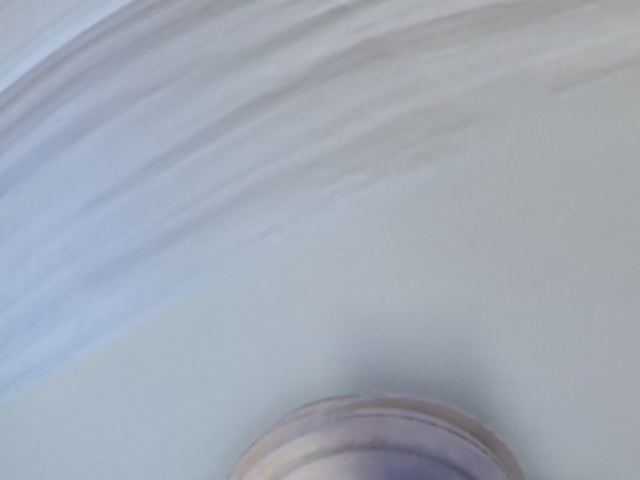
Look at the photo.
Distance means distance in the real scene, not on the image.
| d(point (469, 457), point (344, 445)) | 0.028 metres |
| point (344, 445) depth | 0.093 metres |
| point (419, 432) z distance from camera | 0.091 metres |
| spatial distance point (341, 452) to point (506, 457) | 0.045 metres |
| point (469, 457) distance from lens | 0.088 metres |
